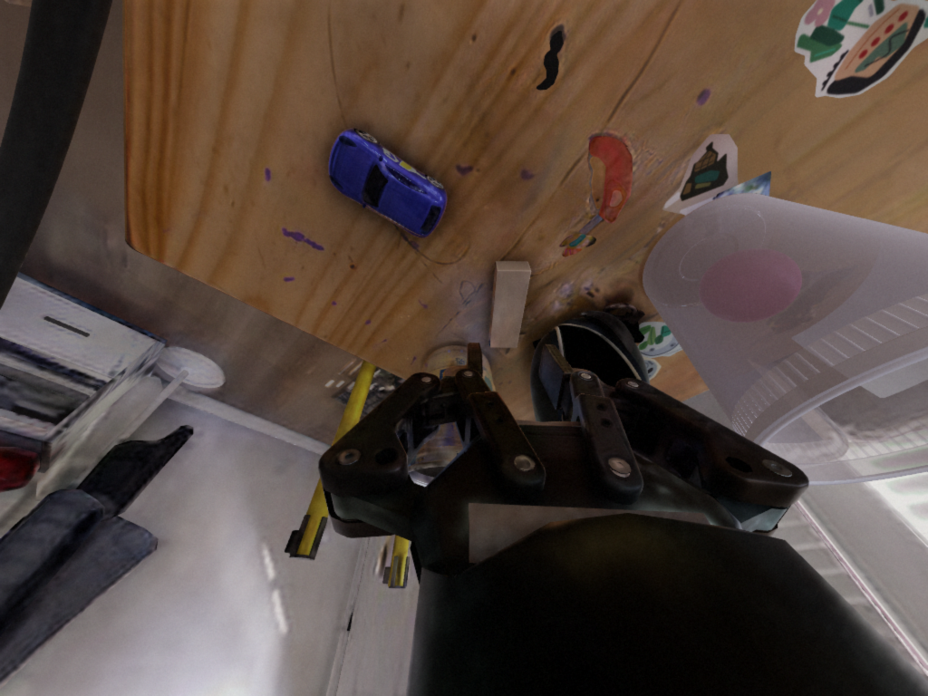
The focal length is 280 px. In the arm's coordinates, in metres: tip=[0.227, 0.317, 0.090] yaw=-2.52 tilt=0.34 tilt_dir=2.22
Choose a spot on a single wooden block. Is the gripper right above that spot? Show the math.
Single wooden block: pixel (515, 273)
Going straight down, the gripper lands at: (500, 301)
Error right in the picture ≈ 0.007 m
Error up in the picture ≈ 0.024 m
Picture right, in the arm's axes = (cos(yaw), sin(yaw)) = (cos(-2.52), sin(-2.52)) = (-0.813, -0.582)
Picture up, in the arm's axes = (-sin(yaw), cos(yaw)) = (0.582, -0.813)
Move = error right · picture right + error up · picture up = 0.007 · (-0.813, -0.582) + 0.024 · (0.582, -0.813) = (0.008, -0.024) m
Target = tip + move = (0.227, 0.317) + (0.008, -0.024) = (0.235, 0.293) m
Length of the move = √(0.008² + (-0.024)²) = 0.025 m
Lined up (within 0.02 m)? 0.025 ≥ 0.02, so no
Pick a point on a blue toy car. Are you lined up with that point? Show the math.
Blue toy car: pixel (351, 167)
Going straight down, the gripper lands at: (500, 301)
Error right in the picture ≈ -0.094 m
Error up in the picture ≈ 0.086 m
Picture right, in the arm's axes = (cos(yaw), sin(yaw)) = (cos(-2.52), sin(-2.52)) = (-0.813, -0.582)
Picture up, in the arm's axes = (-sin(yaw), cos(yaw)) = (0.582, -0.813)
Move = error right · picture right + error up · picture up = -0.094 · (-0.813, -0.582) + 0.086 · (0.582, -0.813) = (0.126, -0.015) m
Target = tip + move = (0.227, 0.317) + (0.126, -0.015) = (0.353, 0.302) m
Length of the move = √(0.126² + (-0.015)²) = 0.127 m
Lined up (within 0.02 m)? 0.127 ≥ 0.02, so no
